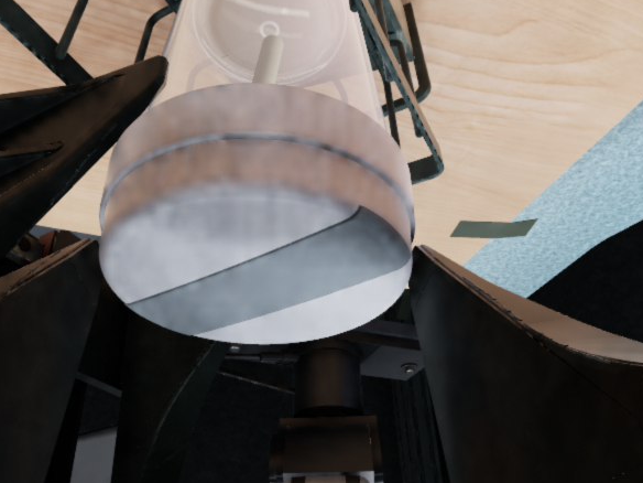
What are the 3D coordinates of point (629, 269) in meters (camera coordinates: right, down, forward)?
(0.629, 0.056, 1.145)

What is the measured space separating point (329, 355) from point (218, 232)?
0.381 metres

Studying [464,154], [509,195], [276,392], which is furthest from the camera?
[276,392]

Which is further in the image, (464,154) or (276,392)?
(276,392)

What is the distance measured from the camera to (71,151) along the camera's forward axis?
5.13 inches

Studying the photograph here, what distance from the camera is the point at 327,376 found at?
0.473 metres

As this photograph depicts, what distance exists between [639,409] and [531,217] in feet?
4.763

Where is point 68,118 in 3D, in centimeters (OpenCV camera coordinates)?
(-6.9, -3.4, 14.4)

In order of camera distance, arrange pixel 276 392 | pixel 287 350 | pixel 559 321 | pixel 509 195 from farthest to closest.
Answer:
pixel 276 392 → pixel 287 350 → pixel 509 195 → pixel 559 321

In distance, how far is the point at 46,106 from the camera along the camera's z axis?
150 millimetres

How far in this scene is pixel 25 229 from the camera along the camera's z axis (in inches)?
5.07

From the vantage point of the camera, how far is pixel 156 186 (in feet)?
0.367

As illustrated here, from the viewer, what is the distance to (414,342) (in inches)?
20.36

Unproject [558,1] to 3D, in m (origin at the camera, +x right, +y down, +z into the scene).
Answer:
(0.111, -0.112, 0.253)

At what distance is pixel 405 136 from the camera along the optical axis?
0.322 meters

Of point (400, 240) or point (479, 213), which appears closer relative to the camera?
point (400, 240)

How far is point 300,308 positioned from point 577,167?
4.198ft

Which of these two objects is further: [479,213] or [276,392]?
[276,392]

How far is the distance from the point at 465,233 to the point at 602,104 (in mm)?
133

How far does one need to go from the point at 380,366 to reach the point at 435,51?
0.349 meters

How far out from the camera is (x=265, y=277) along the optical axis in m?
0.133

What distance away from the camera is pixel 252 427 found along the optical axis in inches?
61.43
